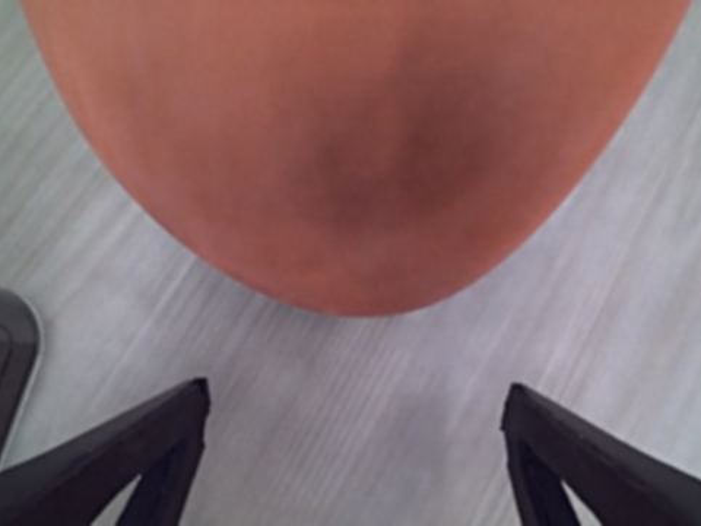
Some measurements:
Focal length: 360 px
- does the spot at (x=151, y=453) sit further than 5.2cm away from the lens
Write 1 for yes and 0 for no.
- 1
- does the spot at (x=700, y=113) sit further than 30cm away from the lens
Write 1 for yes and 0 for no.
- 0
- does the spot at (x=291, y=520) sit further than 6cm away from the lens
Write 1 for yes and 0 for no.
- 1
